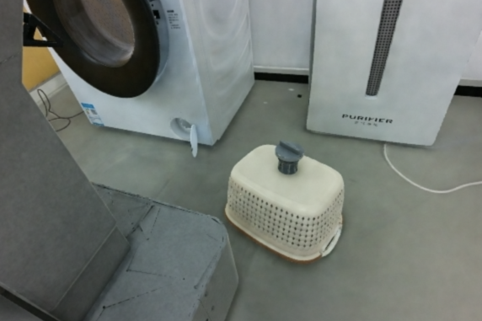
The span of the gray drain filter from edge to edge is 5.8 cm.
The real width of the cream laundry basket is 30.9 cm.
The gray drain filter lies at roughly 66.8 cm from the camera.
